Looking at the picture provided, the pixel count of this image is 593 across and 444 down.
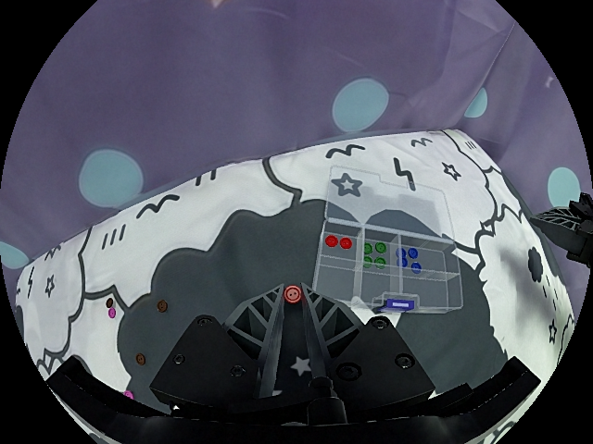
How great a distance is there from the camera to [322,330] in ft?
0.215

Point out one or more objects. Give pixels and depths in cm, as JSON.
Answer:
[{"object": "clear storage box", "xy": [370, 207], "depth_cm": 17.4}]

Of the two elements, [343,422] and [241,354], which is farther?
[241,354]

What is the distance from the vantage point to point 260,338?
7.0 centimetres

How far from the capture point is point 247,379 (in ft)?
0.114

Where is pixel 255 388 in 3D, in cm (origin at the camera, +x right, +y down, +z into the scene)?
(-0.9, 3.6, 3.3)

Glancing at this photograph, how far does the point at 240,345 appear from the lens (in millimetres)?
60

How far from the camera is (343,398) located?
0.030 meters

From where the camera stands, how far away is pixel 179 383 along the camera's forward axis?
29 mm

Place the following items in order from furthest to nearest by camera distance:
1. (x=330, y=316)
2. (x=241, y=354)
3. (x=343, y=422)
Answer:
(x=330, y=316), (x=241, y=354), (x=343, y=422)

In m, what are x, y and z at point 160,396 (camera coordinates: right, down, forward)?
(-0.030, 0.038, 0.026)

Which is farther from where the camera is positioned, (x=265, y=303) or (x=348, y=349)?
(x=265, y=303)

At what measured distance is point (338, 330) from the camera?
76 millimetres

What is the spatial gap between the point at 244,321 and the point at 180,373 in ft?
0.135

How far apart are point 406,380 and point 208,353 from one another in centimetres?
4.7

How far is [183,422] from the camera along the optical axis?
0.014 metres

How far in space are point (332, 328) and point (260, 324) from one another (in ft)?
0.097
